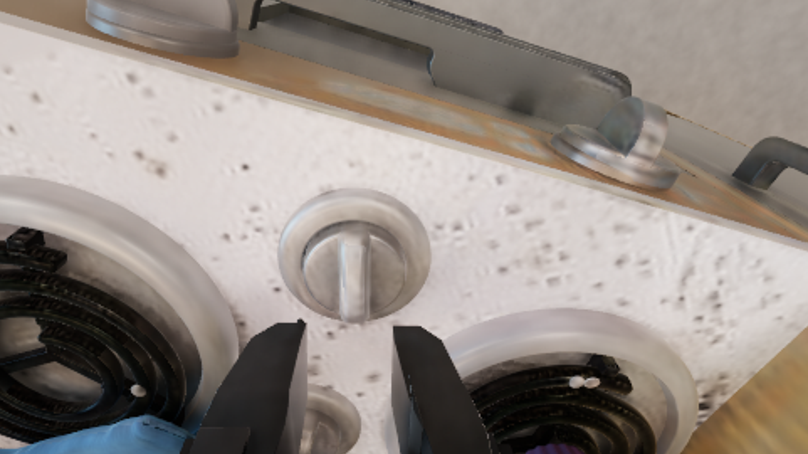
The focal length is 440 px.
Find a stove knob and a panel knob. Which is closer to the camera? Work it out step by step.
Stove knob: at (362, 273), depth ≈ 13.7 cm
Panel knob: at (624, 133), depth ≈ 18.4 cm
Compare the depths: 13.7 < 18.4
Closer: stove knob
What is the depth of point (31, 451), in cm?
17.2
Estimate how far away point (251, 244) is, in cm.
15.5
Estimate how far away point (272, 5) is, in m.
0.383
